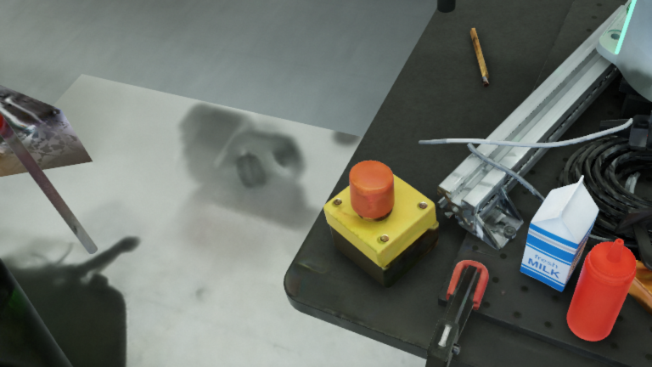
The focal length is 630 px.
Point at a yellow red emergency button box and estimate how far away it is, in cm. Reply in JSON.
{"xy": [390, 243], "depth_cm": 52.8}
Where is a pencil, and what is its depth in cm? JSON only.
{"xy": [473, 34], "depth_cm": 76.7}
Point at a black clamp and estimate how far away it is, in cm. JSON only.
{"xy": [438, 352], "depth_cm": 47.4}
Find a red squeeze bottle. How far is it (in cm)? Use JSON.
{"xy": [596, 311], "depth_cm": 47.1}
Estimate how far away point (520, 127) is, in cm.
61.3
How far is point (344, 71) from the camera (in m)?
1.826
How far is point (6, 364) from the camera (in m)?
1.028
